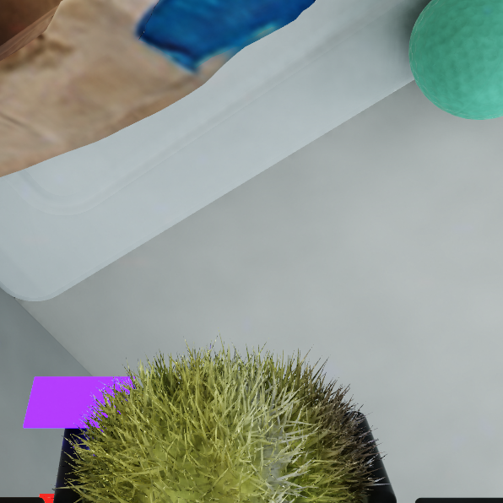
<question>Determine the axial distance between the fingertips and the green ball.
A. 52.6cm
B. 26.9cm
C. 13.8cm</question>
<answer>C</answer>
<question>The green ball is the target. How far do I shift sideways and vertically to align?
A. 8.1cm left / 5.3cm up
B. 8.1cm left / 5.3cm down
C. 8.1cm right / 5.3cm down
D. 8.1cm right / 5.3cm up</question>
<answer>D</answer>
